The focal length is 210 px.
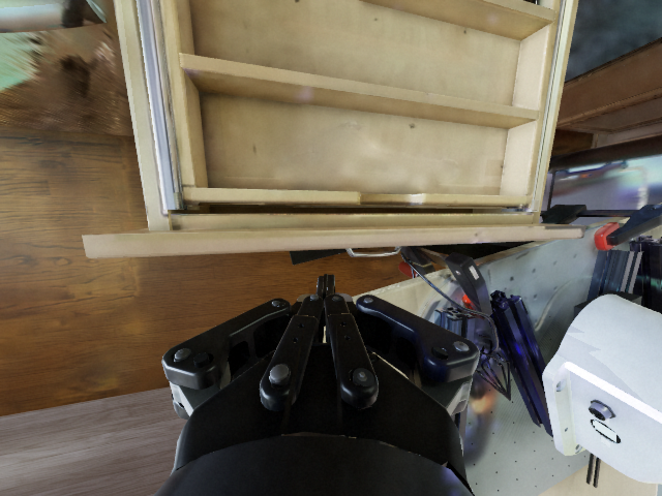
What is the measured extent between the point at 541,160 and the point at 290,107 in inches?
11.88

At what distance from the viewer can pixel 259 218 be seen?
19.2 cm

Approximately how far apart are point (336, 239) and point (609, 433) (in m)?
0.381

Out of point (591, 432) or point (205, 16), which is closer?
point (205, 16)

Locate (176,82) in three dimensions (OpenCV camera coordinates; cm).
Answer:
(-11.8, -12.6, 16.1)

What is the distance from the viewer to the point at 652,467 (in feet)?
0.698

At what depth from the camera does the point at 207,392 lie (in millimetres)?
78

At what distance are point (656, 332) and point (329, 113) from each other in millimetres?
399

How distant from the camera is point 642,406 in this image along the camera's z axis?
196 mm

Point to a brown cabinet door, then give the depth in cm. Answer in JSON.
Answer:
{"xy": [627, 118], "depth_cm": 104.4}

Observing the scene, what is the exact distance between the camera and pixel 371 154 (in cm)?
24.0

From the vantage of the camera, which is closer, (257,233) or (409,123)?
(257,233)

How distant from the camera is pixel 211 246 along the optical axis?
0.510 ft

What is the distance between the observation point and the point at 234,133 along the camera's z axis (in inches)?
8.01

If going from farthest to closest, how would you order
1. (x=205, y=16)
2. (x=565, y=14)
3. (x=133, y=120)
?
1. (x=565, y=14)
2. (x=205, y=16)
3. (x=133, y=120)

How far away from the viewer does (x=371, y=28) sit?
21.6 cm

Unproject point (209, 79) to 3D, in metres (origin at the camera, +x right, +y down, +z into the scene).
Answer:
(-0.099, -0.138, 0.172)

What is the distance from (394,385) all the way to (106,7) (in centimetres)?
54.2
